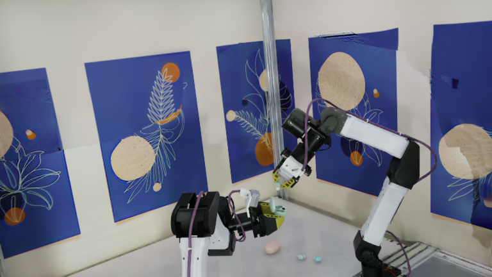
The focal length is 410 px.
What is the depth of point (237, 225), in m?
1.22
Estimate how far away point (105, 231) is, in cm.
156.4
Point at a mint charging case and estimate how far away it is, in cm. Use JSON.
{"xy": [278, 209], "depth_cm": 124.9}
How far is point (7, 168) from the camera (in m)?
1.35
